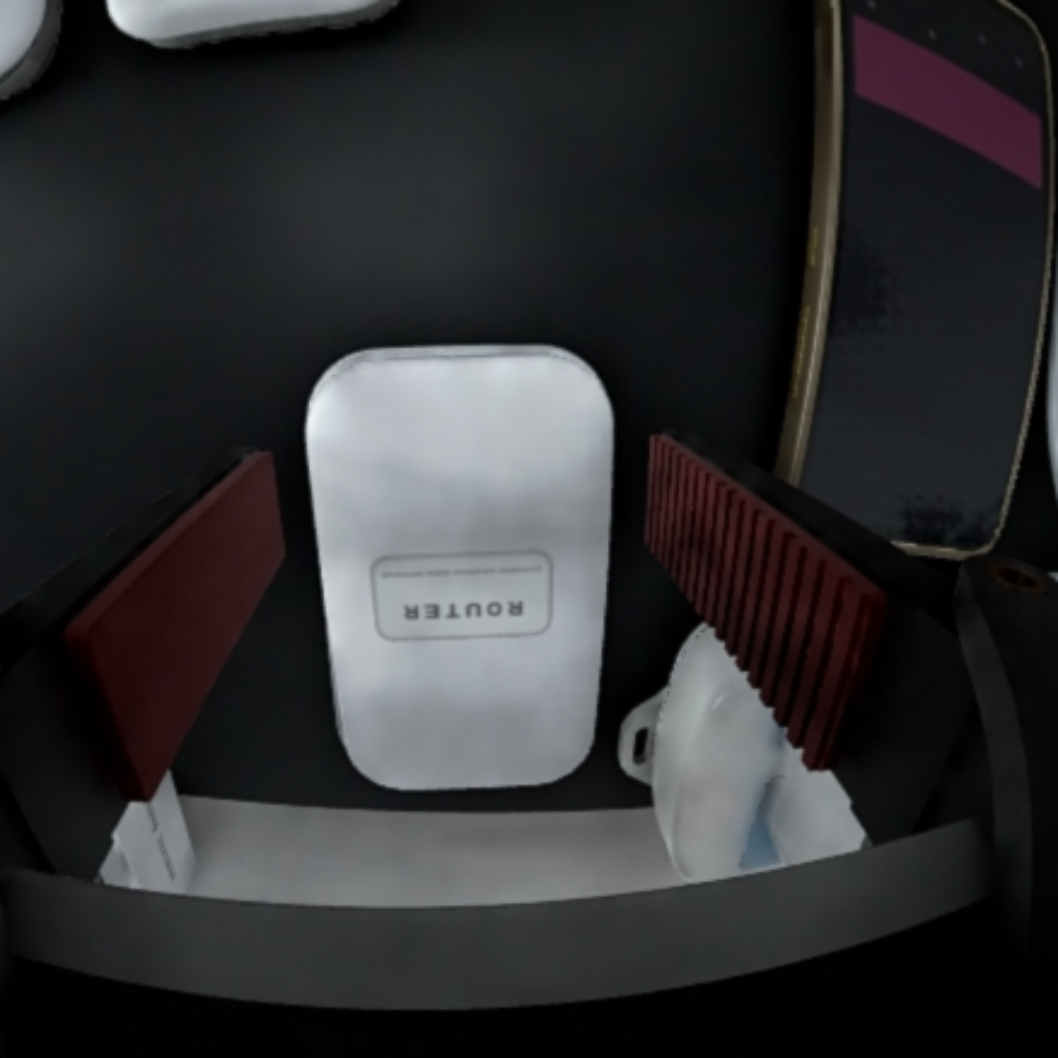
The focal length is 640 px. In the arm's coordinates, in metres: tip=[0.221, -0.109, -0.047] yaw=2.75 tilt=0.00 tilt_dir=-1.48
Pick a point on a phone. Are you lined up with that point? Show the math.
Phone: pixel (907, 327)
Going straight down, the gripper lands at: (461, 477)
Offset right in the picture ≈ 0.104 m
Offset up in the picture ≈ 0.036 m
Picture right, in the arm's axes = (cos(yaw), sin(yaw)) = (cos(2.75), sin(2.75)) = (-0.924, 0.382)
Picture up, in the arm's axes = (-sin(yaw), cos(yaw)) = (-0.382, -0.924)
Move = offset right × picture right + offset up × picture up = 0.104 × (-0.924, 0.382) + 0.036 × (-0.382, -0.924) = (-0.110, 0.006) m
Goal = tip + move = (0.221, -0.109) + (-0.110, 0.006) = (0.111, -0.103) m
Distance to move = √((-0.110)² + 0.006²) = 0.110 m
Lined up (within 0.02 m)? 0.110 ≥ 0.02, so no
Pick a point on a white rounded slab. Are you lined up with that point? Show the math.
White rounded slab: pixel (358, 358)
Going straight down, the gripper lands at: (461, 477)
Offset right in the picture ≈ -0.020 m
Offset up in the picture ≈ 0.024 m
Picture right, in the arm's axes = (cos(yaw), sin(yaw)) = (cos(2.75), sin(2.75)) = (-0.924, 0.382)
Picture up, in the arm's axes = (-sin(yaw), cos(yaw)) = (-0.382, -0.924)
Move = offset right × picture right + offset up × picture up = -0.020 × (-0.924, 0.382) + 0.024 × (-0.382, -0.924) = (0.009, -0.030) m
Goal = tip + move = (0.221, -0.109) + (0.009, -0.030) = (0.230, -0.139) m
Distance to move = √(0.009² + (-0.030)²) = 0.031 m
Lined up (within 0.02 m)? 0.031 ≥ 0.02, so no
